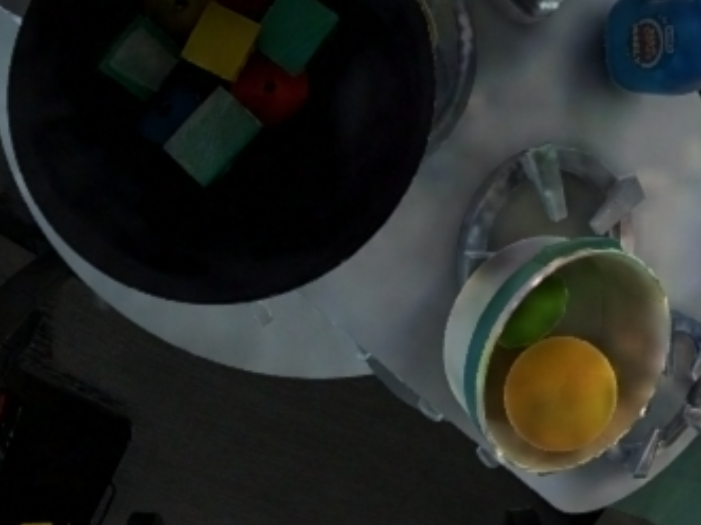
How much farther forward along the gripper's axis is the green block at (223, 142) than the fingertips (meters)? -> 0.149 meters ahead.
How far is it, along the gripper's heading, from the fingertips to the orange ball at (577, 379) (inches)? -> Approximately 4.7 inches.
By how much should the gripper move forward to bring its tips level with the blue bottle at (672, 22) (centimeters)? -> Estimated 20.1 centimeters.
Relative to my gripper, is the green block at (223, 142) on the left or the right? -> Left.
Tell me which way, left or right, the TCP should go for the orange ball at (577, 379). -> That's right.
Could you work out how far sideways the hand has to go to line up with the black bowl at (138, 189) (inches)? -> Something like 3.6 inches left.
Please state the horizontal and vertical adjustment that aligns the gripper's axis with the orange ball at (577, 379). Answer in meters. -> It's 0.125 meters right and 0.071 meters down in the gripper's frame.
